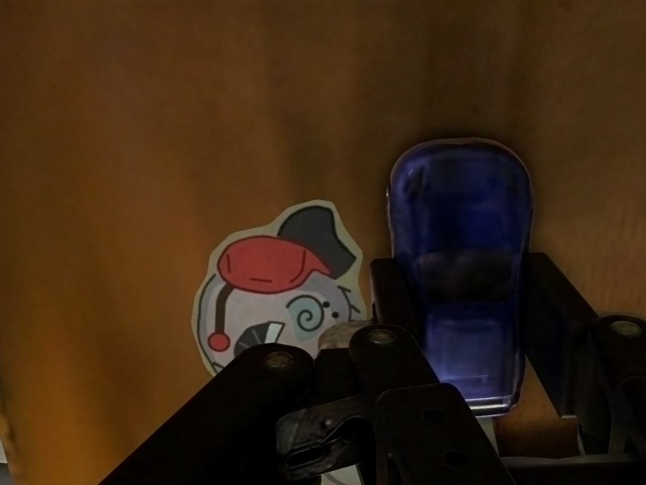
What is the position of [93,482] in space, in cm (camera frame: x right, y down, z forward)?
(-6.9, 7.2, 21.1)

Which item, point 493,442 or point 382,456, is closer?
point 382,456

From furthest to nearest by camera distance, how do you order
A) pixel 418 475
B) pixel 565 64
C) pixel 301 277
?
pixel 301 277
pixel 565 64
pixel 418 475

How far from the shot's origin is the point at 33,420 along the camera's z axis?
0.203 meters

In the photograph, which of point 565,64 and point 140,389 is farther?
point 140,389

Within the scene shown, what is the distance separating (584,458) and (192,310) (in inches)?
4.66

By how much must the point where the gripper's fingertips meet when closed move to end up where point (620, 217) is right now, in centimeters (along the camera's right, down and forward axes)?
(4.4, -1.8, 1.0)

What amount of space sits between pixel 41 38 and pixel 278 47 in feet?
0.182

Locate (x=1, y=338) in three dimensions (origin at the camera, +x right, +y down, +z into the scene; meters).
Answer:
(-0.089, 0.027, 0.193)

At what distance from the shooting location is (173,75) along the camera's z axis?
16.7 cm

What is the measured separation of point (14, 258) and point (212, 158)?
60mm

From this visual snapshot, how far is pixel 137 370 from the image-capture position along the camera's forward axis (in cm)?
19.7

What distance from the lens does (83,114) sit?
17.0 cm

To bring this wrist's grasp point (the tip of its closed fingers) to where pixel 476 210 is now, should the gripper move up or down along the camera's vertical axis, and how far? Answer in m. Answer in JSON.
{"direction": "up", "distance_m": 0.019}

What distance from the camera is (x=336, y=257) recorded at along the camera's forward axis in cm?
18.4

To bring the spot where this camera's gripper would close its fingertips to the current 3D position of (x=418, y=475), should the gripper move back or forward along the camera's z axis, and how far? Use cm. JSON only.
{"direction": "back", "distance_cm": 8.6}

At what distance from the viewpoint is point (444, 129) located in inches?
6.75

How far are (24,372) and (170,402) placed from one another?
4.1 centimetres

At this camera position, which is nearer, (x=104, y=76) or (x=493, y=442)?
(x=104, y=76)

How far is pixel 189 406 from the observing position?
0.106 meters

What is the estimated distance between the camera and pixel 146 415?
0.203 meters

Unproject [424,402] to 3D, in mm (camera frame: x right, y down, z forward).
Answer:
(14, 22, 97)

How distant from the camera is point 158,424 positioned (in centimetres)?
20.4

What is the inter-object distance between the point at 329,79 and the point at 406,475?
105 mm

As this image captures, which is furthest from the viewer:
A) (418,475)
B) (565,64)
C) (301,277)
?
(301,277)

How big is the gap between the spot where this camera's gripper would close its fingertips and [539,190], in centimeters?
3.4

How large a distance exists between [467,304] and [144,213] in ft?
0.278
